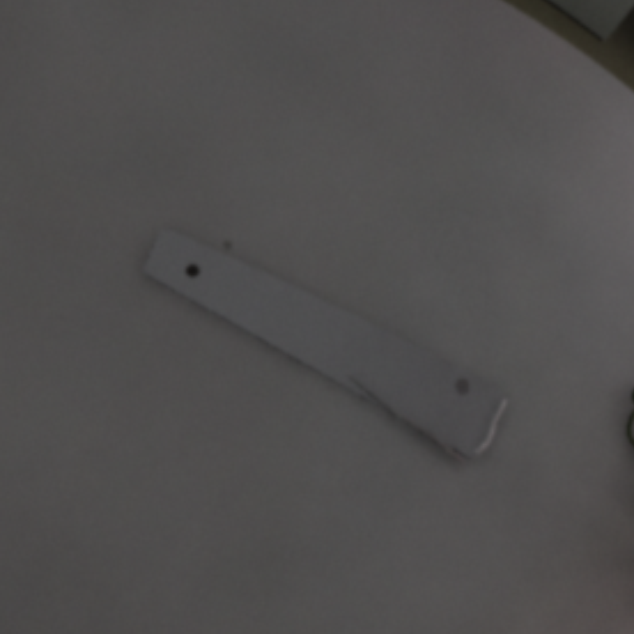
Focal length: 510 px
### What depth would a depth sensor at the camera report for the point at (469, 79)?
51.8 centimetres or so.

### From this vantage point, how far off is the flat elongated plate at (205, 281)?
Somewhere near 36.0 centimetres.

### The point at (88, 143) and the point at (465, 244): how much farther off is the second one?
5.9 centimetres farther.

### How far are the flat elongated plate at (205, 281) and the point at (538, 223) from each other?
Estimated: 32.3 centimetres.

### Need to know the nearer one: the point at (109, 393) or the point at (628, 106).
Looks like the point at (109, 393).

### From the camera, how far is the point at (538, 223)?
46.9 centimetres.

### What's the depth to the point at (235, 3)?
It's about 47.3 centimetres away.

